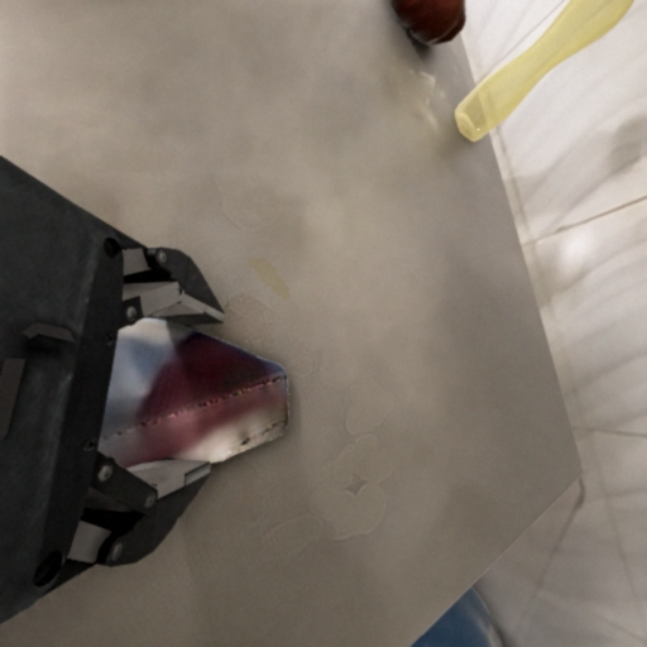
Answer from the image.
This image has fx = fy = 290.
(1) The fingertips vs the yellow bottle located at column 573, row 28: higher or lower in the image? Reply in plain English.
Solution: The fingertips are lower in the image.
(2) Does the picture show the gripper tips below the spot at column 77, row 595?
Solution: No.
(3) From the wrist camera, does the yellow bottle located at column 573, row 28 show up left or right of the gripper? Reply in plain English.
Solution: For the yellow bottle, it's right.
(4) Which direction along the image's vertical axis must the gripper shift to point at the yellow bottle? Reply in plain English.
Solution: Go up.
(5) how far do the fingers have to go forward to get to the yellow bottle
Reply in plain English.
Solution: Approx. 69mm.
